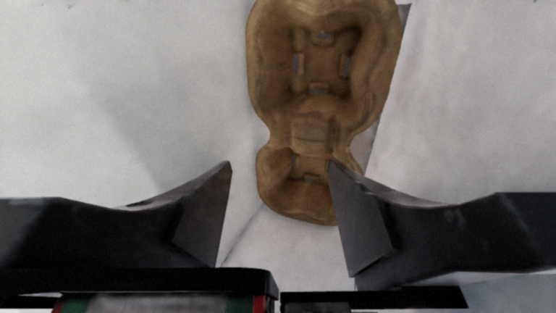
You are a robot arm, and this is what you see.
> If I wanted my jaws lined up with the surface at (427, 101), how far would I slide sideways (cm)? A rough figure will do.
Right 8 cm
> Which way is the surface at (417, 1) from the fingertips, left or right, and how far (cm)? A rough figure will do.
Right 10 cm
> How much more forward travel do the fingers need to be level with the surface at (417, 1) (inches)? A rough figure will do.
About 3 in
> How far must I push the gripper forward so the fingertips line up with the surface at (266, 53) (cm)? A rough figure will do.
About 7 cm
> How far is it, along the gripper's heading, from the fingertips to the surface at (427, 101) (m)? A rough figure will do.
About 0.01 m
